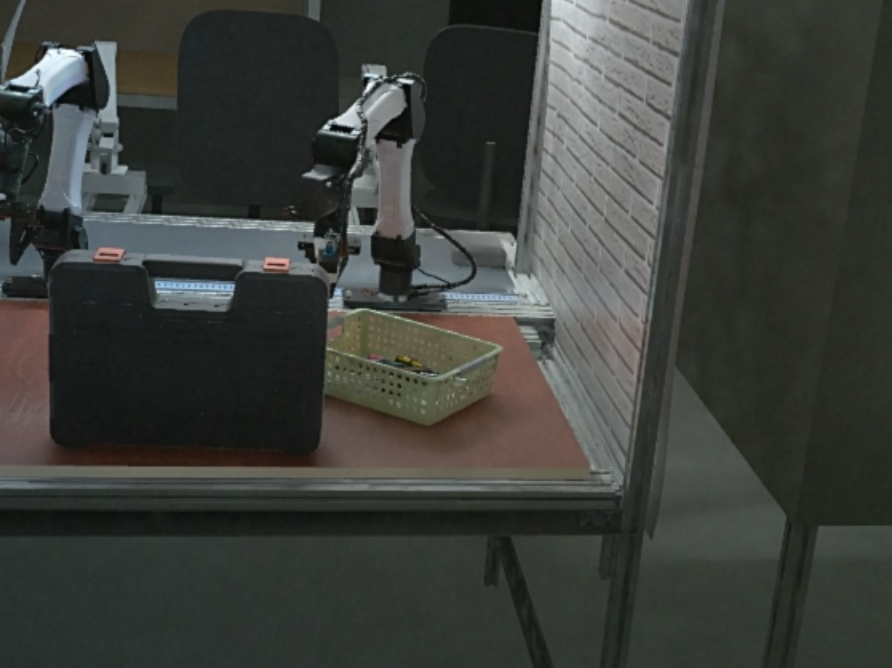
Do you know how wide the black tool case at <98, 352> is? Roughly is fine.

That'd be about 37 centimeters.

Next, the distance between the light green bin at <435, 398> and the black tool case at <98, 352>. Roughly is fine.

Around 51 centimeters.

